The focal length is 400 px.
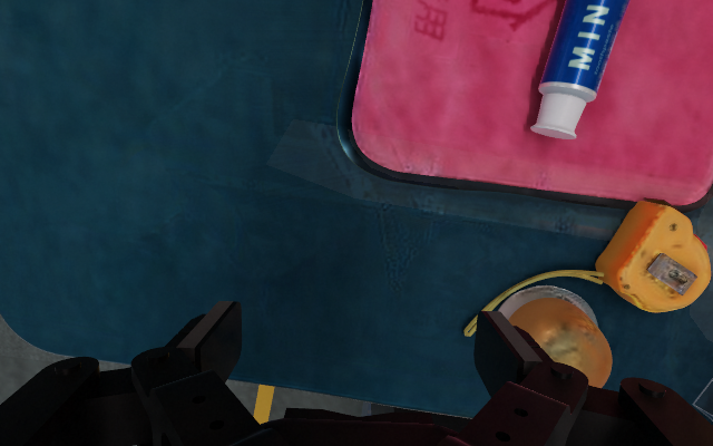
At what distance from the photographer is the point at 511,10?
288 mm

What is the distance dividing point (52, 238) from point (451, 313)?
0.34 m

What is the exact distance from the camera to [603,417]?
93 millimetres

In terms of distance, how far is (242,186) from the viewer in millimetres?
320

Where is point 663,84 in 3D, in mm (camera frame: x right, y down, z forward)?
(227, -102, 297)

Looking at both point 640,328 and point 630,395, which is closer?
point 630,395

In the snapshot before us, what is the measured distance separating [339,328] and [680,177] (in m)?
0.29

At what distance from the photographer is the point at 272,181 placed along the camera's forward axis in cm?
31.9

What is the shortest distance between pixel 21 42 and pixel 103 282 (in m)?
0.19

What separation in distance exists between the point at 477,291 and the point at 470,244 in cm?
4.1

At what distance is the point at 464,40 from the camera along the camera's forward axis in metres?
0.29

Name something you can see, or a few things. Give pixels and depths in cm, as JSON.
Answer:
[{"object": "toothpaste tube", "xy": [572, 59], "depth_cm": 26.1}, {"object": "orange tape measure", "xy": [640, 267], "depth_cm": 29.2}]

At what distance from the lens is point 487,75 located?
29.6cm

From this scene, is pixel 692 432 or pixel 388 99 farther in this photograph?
pixel 388 99

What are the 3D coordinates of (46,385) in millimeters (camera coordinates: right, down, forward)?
(-68, 35, 88)

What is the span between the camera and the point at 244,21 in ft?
0.97

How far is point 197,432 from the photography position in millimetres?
68

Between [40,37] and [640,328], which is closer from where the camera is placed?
[40,37]
